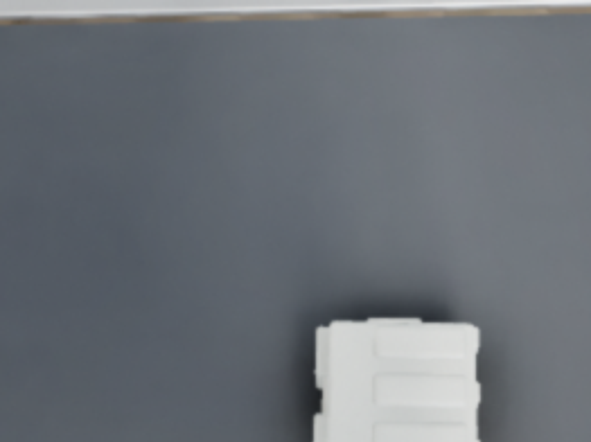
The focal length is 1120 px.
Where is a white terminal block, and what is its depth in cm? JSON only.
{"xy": [400, 370], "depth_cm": 17.2}
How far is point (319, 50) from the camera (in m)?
0.203
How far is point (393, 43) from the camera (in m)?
0.204
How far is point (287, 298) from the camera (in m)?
0.188
